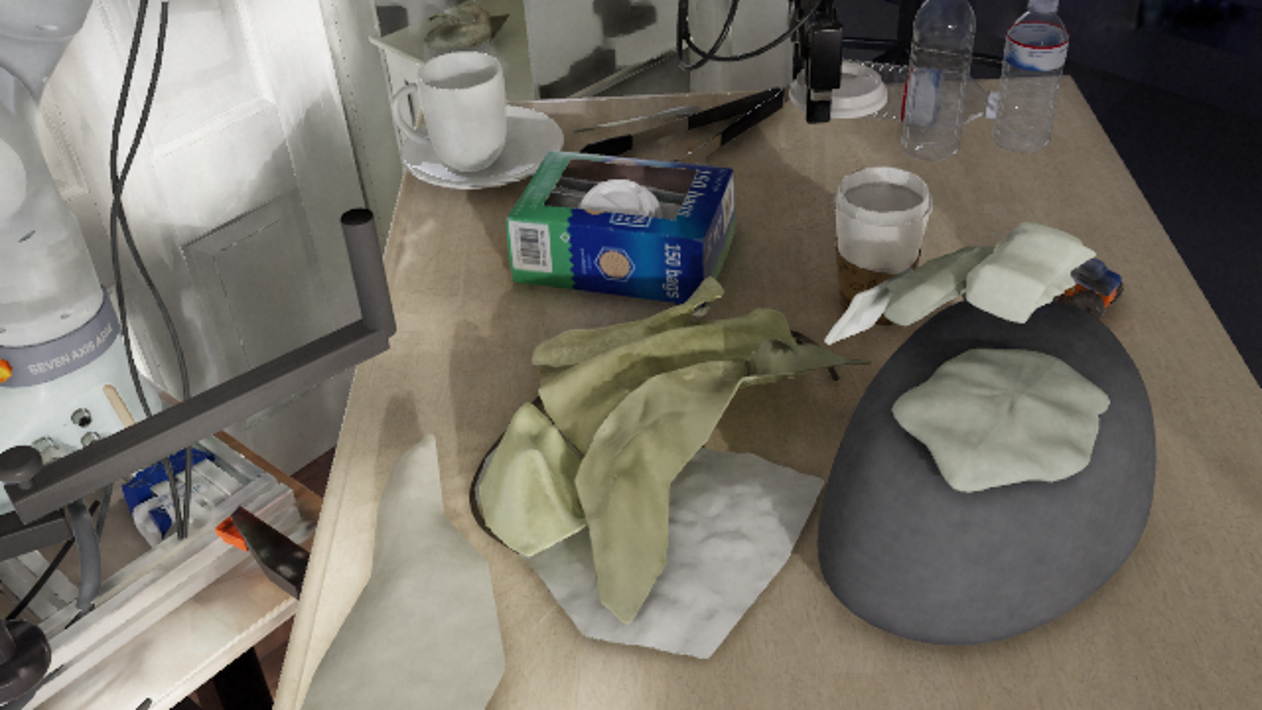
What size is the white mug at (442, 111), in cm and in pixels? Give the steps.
Physical size: about 13.3 cm
Edge pixels: (390, 111), (506, 111)
Size in pixels = 506 - 390 = 116 px
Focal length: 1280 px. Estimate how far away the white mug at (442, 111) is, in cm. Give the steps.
Depth = focal length * physical size / size in pixels = 1280 * 13.3 / 116 = 146.8 cm
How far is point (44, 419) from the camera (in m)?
1.147
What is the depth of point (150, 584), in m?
1.084
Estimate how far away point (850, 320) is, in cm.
91.8
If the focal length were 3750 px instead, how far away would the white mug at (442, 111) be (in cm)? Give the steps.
Depth = focal length * physical size / size in pixels = 3750 * 13.3 / 116 = 430.0 cm
